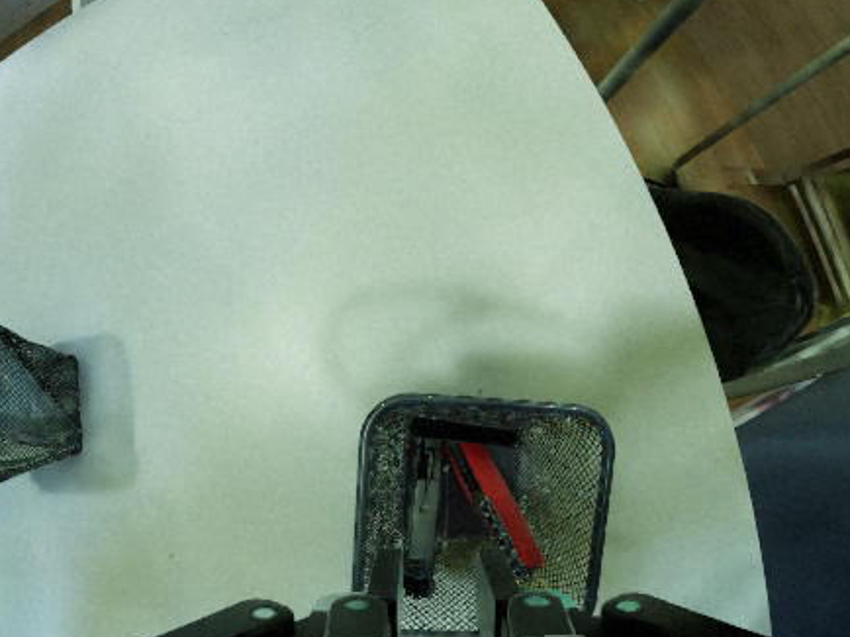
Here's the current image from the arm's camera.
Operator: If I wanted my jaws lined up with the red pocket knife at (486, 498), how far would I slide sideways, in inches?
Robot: 1.1 in to the right
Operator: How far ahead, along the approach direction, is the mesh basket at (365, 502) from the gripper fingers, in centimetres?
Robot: 4.1 cm
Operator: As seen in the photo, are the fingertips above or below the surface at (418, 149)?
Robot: below
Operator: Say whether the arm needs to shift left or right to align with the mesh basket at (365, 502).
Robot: left
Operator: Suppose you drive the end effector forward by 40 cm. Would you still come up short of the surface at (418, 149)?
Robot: nope
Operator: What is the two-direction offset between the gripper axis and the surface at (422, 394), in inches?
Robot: 0.2 in to the left / 2.1 in up
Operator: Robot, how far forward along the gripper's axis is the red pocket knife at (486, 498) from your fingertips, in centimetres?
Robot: 10.5 cm
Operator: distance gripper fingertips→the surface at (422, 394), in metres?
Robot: 0.069 m
